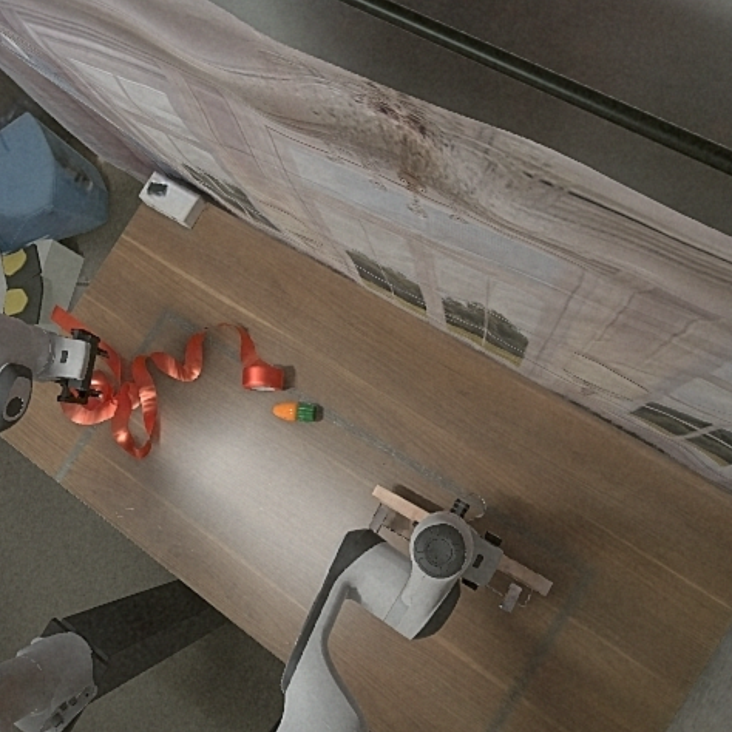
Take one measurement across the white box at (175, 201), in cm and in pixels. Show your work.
True span ≈ 14.4 cm
Edge pixels: (146, 184), (200, 215)
Span in pixels = √((200 − 146)² + (215 − 184)²) = 62 px
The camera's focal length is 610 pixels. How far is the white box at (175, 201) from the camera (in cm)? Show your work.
Depth = focal length × true span ÷ span in pixels = 610 × 14.4 ÷ 62 = 141.7 cm
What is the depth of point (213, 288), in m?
1.385
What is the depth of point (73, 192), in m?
2.248
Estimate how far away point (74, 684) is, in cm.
124.3
